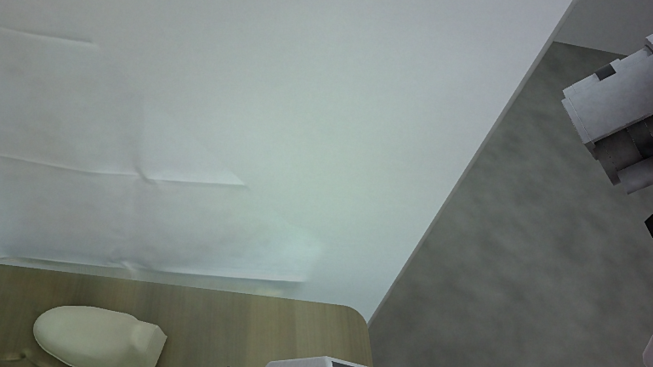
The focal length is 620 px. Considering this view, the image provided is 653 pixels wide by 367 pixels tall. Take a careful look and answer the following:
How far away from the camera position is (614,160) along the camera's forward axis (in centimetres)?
54.2

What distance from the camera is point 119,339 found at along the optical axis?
2.311 feet

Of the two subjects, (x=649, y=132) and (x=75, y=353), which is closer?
(x=649, y=132)

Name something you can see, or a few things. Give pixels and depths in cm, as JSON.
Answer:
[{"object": "beige shoe tree", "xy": [92, 347], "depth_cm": 70.1}]

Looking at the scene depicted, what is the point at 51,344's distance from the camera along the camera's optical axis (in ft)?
2.323

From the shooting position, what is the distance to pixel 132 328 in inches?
28.16

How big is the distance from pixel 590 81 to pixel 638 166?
88 millimetres

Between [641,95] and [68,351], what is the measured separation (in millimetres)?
643

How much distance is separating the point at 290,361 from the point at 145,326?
1.074ft

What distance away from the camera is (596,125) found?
0.516 metres

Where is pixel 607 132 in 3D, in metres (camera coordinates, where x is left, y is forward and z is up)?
(-0.233, 0.511, 0.043)

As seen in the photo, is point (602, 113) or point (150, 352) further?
point (150, 352)

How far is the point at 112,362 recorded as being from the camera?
704 mm

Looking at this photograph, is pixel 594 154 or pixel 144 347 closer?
pixel 594 154

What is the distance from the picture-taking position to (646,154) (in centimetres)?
53.3

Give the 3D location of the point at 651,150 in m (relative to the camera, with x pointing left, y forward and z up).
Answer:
(-0.280, 0.530, 0.028)

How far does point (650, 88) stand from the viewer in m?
0.499
